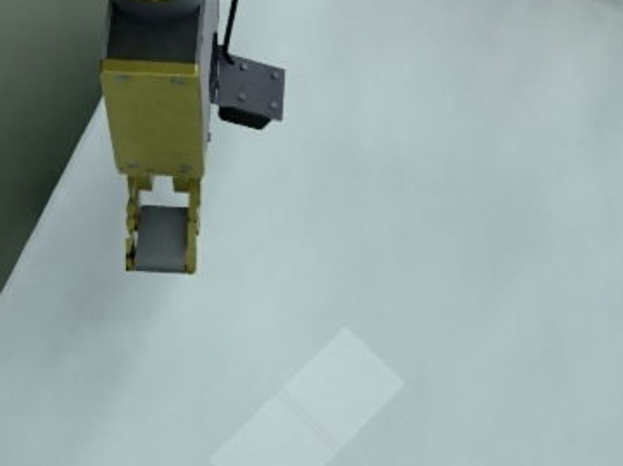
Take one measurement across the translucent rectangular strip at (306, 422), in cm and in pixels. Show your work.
Real size ≈ 4.8 cm
Endpoints: (276, 392), (336, 451)
Apparent size = sqrt((336 - 276)^2 + (451 - 392)^2) = 84 px
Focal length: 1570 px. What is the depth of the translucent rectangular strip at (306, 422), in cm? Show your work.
Depth = focal length * real size / apparent size = 1570 * 4.8 / 84 = 89.7 cm
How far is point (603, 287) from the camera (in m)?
0.941
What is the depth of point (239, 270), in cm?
93.8
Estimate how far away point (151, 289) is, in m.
0.929
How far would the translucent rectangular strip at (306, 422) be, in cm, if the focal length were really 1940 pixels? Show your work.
Depth = focal length * real size / apparent size = 1940 * 4.8 / 84 = 110.9 cm
